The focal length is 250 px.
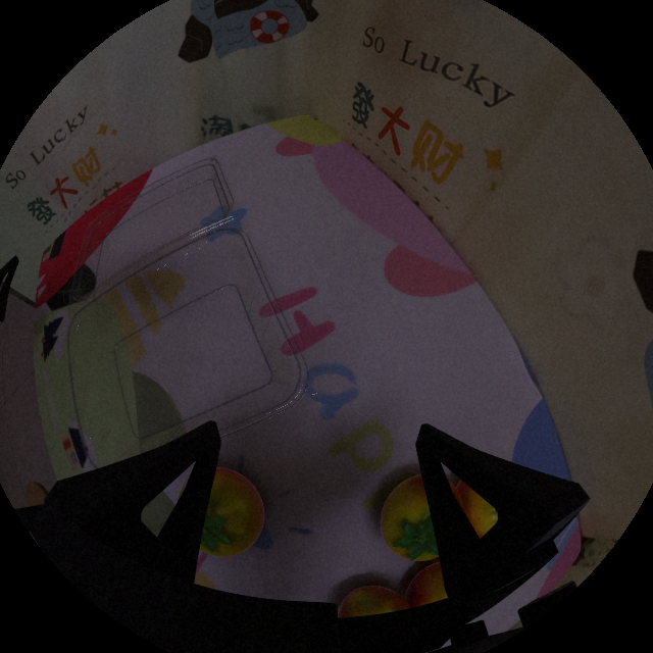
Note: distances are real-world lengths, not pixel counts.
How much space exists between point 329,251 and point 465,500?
0.887 ft

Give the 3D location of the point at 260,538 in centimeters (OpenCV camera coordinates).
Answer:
(-5.9, 19.0, 16.1)

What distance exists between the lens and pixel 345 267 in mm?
249

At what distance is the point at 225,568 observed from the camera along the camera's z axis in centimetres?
14.4

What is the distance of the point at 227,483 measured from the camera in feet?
0.465

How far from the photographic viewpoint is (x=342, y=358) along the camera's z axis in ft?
0.720

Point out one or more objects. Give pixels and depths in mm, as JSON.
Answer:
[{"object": "clear plastic box", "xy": [197, 312], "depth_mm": 224}]

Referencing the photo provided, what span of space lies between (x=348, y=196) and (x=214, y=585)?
1.546 ft

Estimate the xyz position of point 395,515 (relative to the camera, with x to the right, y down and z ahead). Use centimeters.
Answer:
(4.9, 13.5, 13.8)

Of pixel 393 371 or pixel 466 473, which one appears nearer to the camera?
pixel 466 473

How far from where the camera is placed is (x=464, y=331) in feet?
0.773

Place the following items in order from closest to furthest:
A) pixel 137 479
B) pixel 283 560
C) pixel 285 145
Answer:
pixel 137 479 → pixel 283 560 → pixel 285 145

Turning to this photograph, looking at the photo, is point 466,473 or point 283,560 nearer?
point 466,473

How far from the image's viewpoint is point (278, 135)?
330mm

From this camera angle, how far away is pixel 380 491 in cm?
18.3

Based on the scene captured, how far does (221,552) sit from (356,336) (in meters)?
0.214

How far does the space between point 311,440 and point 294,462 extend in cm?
2.5

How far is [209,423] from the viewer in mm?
93
